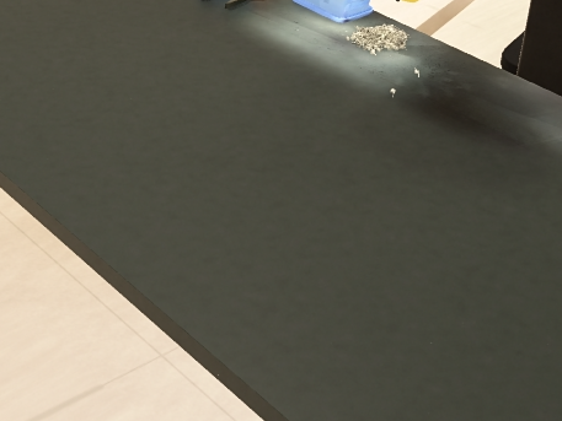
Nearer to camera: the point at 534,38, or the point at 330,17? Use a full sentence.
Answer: Comparing how far the point at 534,38 and the point at 330,17 are from the camera, the nearer is the point at 330,17.
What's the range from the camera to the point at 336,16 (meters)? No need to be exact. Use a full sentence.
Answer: Measured from the camera, the point at 336,16 is 1.7 metres away.
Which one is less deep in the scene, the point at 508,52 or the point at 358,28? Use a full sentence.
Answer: Out of the point at 508,52 and the point at 358,28, closest to the camera is the point at 358,28.
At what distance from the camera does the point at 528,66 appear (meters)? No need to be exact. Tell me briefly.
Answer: The depth of the point at 528,66 is 2.0 metres.
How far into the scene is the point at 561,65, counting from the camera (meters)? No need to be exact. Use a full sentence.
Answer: Measured from the camera, the point at 561,65 is 2.0 metres away.
